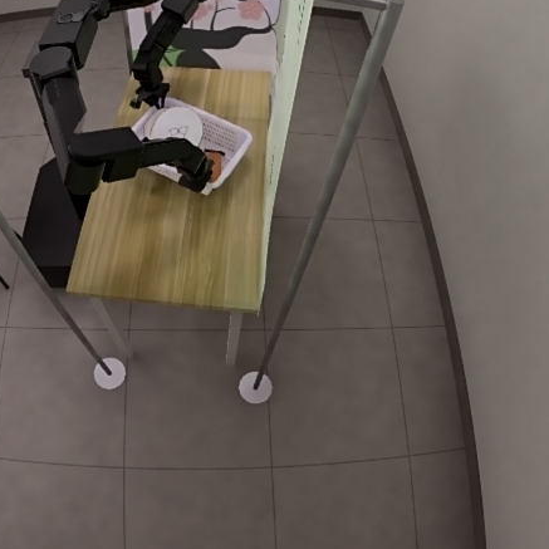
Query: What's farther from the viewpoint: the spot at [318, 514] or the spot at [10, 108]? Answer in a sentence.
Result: The spot at [10, 108] is more distant.
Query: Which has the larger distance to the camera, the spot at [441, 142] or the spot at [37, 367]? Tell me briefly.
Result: The spot at [441, 142].
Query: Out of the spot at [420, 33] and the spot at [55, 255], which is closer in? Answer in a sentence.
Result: The spot at [55, 255] sits closer.
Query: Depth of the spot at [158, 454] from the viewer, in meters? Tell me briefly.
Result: 1.73 meters, roughly.
